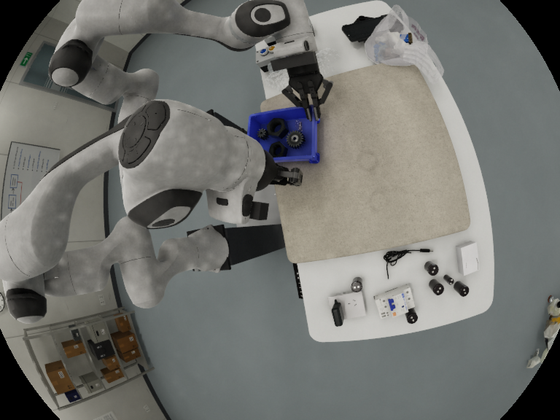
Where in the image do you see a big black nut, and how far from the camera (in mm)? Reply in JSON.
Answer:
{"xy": [270, 125], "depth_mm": 564}

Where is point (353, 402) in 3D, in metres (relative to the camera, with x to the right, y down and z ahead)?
(0.592, 1.553, 1.111)

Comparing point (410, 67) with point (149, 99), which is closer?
point (410, 67)

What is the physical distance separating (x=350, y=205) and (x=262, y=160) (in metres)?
0.30

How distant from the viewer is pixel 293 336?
1.34 meters

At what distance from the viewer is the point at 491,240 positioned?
14.65 inches

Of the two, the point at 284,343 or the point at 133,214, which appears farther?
the point at 284,343

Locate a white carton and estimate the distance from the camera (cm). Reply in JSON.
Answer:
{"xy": [468, 260], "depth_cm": 37.5}

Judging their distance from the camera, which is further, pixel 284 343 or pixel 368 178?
pixel 284 343

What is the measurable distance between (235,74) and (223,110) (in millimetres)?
388

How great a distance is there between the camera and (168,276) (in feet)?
1.61

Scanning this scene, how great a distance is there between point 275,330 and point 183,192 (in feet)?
4.95

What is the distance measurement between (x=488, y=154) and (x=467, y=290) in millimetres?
1146

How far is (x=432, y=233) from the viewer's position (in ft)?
1.37

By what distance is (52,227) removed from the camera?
0.537 feet

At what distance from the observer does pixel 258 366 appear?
145.4 centimetres

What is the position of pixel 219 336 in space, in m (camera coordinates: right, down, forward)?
(-0.557, 1.157, 1.620)

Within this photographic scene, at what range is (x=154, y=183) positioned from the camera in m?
0.18

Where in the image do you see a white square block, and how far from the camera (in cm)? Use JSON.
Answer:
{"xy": [357, 308], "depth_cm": 50.7}

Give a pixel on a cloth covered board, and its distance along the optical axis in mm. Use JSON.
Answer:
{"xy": [402, 137], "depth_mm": 451}

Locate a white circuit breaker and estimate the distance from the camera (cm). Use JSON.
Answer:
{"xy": [385, 304], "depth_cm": 46.3}

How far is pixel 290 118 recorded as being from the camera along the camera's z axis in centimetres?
56.5

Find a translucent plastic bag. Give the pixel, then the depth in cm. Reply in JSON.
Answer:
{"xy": [386, 39], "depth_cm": 40.7}
